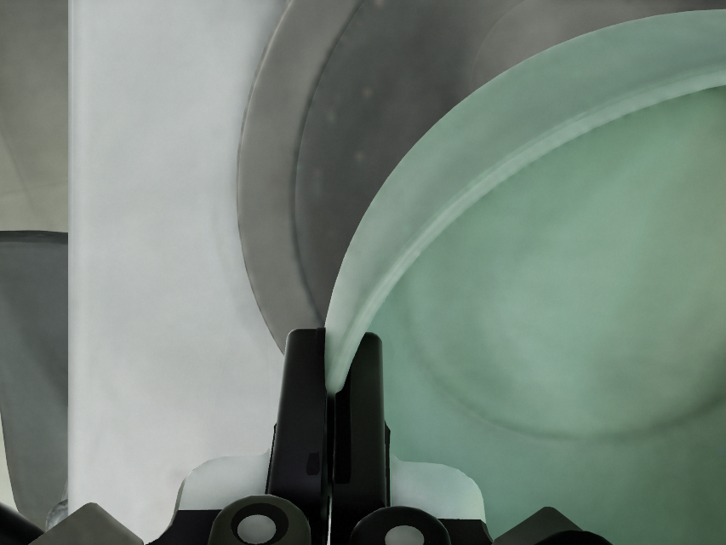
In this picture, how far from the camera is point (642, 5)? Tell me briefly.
250 mm from the camera.
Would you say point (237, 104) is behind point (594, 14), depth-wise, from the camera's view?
no
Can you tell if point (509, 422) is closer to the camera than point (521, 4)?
yes
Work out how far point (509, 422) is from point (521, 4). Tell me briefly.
They're about 105 mm apart.
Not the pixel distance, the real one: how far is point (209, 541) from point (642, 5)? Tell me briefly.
187 mm or so.
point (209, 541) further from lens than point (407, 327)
no
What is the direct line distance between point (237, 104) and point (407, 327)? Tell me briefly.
About 53 mm, straight-line.
